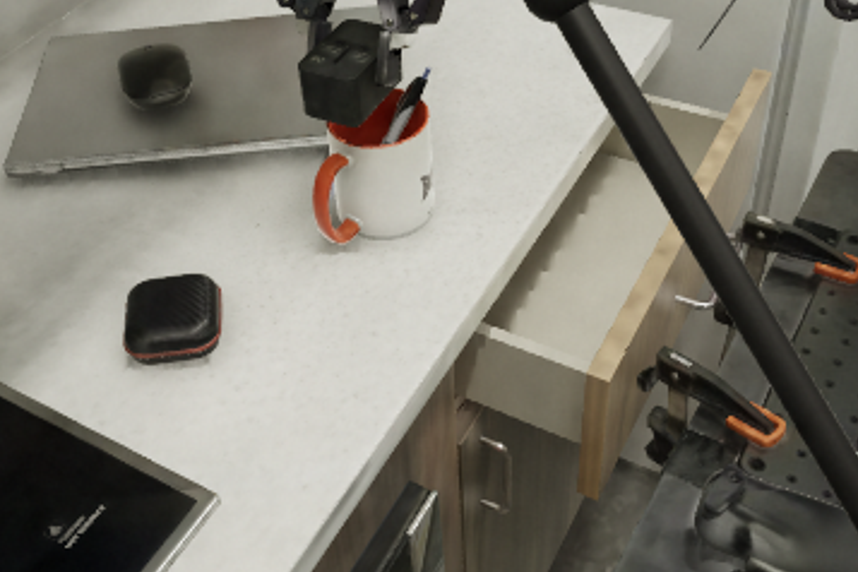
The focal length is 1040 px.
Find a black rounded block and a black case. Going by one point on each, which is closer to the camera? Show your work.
Black rounded block: pixel (159, 66), depth ~ 98.8 cm
Black case: pixel (157, 328), depth ~ 74.9 cm
Comparison: 74.9 < 98.8
Answer: black case
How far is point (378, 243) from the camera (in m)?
0.85
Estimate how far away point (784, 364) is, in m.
0.36
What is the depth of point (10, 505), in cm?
67.3
